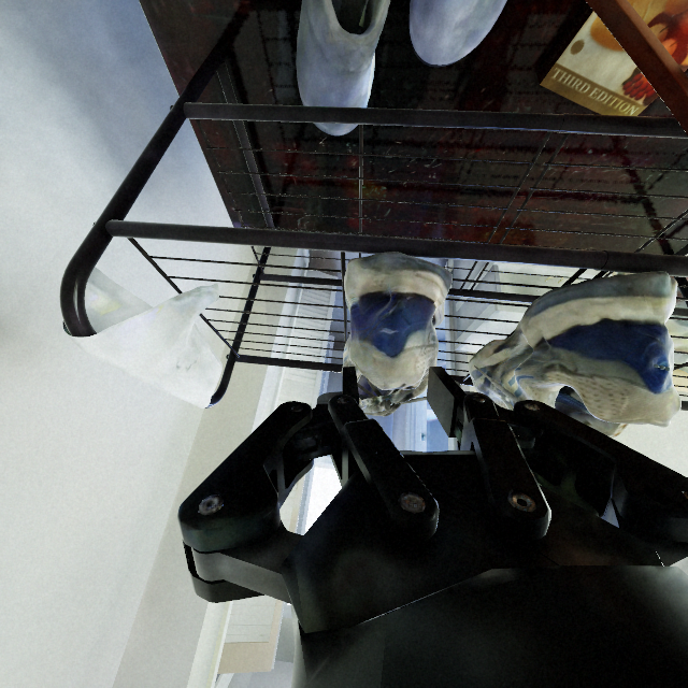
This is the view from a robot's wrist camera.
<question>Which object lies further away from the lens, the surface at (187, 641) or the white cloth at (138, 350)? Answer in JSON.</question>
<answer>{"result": "surface at (187, 641)"}</answer>
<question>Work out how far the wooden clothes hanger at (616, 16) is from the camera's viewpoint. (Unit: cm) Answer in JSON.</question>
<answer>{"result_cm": 23.2}</answer>
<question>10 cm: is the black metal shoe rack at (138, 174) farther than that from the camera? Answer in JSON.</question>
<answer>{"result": true}</answer>
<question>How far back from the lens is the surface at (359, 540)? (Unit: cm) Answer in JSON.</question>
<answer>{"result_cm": 6.5}</answer>
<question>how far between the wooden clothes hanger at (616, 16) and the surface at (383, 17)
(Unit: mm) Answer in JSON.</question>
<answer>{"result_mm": 194}</answer>
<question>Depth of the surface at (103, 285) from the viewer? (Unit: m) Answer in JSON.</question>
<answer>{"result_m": 0.261}</answer>
